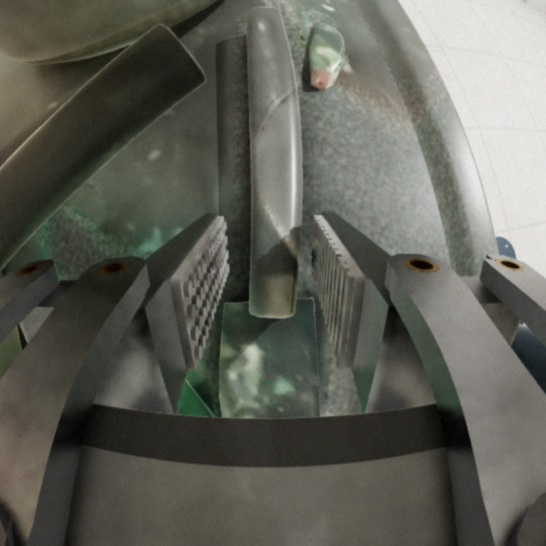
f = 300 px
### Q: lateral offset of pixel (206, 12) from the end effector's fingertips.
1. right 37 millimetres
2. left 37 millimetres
2

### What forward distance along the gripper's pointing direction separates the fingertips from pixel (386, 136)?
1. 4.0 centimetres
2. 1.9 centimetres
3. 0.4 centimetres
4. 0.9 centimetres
1

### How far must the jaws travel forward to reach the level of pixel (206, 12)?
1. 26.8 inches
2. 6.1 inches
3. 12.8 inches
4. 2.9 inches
4

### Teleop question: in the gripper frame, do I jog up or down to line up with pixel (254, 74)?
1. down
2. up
2

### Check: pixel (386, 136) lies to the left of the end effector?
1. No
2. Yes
1

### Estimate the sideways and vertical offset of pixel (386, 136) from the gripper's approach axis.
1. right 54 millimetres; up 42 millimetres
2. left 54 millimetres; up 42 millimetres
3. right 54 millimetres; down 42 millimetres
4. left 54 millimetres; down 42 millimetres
1

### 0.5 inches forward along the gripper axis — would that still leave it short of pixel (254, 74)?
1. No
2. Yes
2

